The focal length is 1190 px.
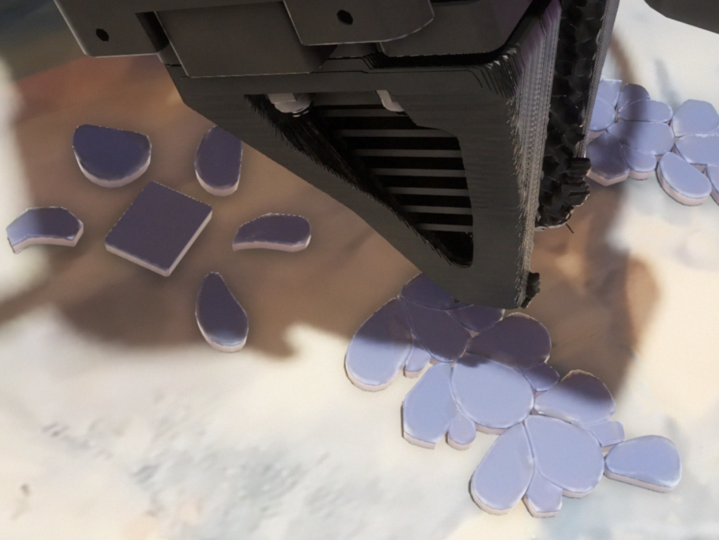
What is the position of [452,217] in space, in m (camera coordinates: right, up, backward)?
(0.018, 0.010, -0.227)

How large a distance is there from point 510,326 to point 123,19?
0.134m

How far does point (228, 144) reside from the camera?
0.306m

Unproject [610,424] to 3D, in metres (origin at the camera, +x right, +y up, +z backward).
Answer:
(0.056, -0.034, -0.266)

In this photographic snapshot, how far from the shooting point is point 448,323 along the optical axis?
27.8cm

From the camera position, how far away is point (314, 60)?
16.8 centimetres

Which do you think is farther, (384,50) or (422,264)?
(422,264)

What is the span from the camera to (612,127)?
1.051ft

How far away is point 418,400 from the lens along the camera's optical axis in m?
0.265

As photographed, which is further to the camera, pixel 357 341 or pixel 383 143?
pixel 357 341

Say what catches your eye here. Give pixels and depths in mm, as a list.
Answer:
- blue petal [642,462]: 261 mm

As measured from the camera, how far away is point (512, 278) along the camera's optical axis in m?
0.229

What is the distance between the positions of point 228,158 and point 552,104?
100 mm

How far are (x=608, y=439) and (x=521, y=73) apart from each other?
115 millimetres

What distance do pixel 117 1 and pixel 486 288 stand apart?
0.315ft

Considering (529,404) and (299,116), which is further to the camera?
(529,404)

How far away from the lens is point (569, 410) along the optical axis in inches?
10.51

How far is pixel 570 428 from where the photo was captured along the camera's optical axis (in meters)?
0.264
